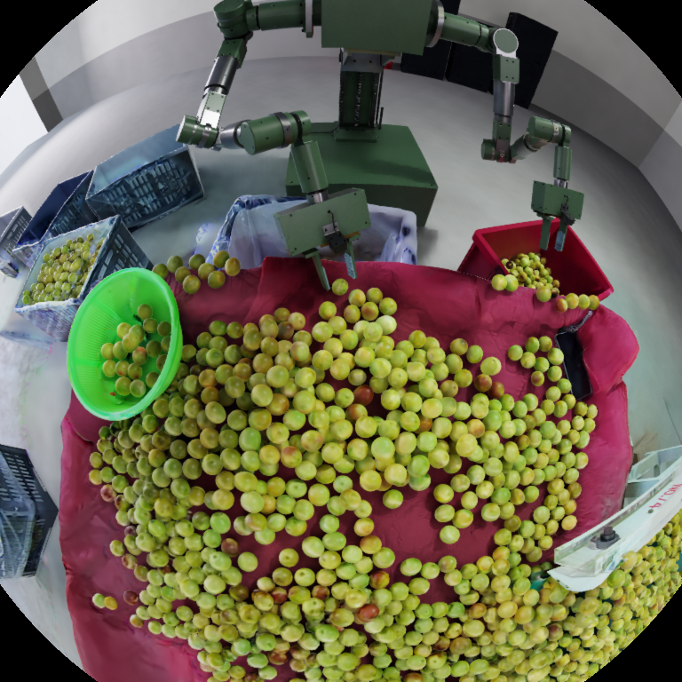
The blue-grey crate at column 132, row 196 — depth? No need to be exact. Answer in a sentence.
The scene depth at the blue-grey crate at column 132, row 196 is 92 cm.
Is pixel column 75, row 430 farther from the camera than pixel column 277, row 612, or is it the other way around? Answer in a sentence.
Between pixel column 75, row 430 and pixel column 277, row 612, the object deeper in the scene is pixel column 75, row 430.
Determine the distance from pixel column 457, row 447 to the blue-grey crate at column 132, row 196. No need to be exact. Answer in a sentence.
The actual distance between pixel column 457, row 447 and the blue-grey crate at column 132, row 196 is close to 145 cm.
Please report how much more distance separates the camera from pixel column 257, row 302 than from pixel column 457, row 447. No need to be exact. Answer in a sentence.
In this image, pixel column 257, row 302 is behind pixel column 457, row 447 by roughly 10 cm.
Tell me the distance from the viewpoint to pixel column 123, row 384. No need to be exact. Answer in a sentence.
Relative to the camera, pixel column 123, row 384 sits at a depth of 43 cm.
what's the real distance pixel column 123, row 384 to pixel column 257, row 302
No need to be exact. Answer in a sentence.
distance from pixel column 123, row 384 to pixel column 257, row 302 is roughly 30 cm
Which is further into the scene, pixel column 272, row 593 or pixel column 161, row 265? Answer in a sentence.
Measured from the camera, the farther of pixel column 272, row 593 and pixel column 161, row 265 is pixel column 161, row 265.
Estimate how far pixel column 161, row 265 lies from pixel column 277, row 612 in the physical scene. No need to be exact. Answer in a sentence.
distance from pixel column 277, row 612 to pixel column 161, row 265 is roughly 67 cm
